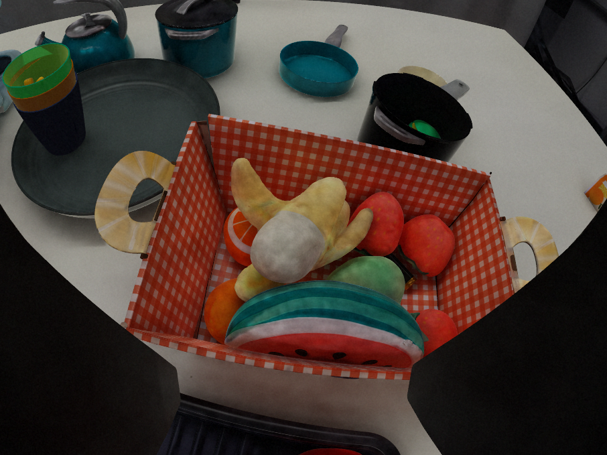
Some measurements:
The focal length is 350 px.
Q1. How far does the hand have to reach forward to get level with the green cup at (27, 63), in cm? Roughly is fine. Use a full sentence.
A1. The approach depth from the fingertips to the green cup at (27, 63) is about 23 cm.

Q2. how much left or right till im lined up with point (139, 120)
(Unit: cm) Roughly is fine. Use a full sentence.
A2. The arm's lateral step to align the jaws with point (139, 120) is 17 cm left.

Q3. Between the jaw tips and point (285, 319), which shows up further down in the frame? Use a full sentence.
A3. The jaw tips are further down in the frame.

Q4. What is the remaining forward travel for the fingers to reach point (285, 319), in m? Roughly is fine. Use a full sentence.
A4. Along where the gripper points, the separation between its tips and point (285, 319) is 0.11 m.

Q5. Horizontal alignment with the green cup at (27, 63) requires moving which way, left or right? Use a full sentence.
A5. Relative to the end effector, the green cup at (27, 63) falls on the left.

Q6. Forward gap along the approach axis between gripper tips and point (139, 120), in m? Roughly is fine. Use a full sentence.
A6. The approach depth from the fingertips to point (139, 120) is about 0.33 m.

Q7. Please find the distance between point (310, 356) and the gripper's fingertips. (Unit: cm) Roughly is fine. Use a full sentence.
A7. Point (310, 356) lies roughly 13 cm from the fingertips.

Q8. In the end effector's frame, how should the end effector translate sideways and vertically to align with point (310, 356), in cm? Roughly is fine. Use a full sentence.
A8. In the gripper's frame, pointing the fingers straight at point (310, 356) calls for a shift of 2 cm right and 5 cm down.

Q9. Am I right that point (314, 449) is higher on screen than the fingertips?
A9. No.

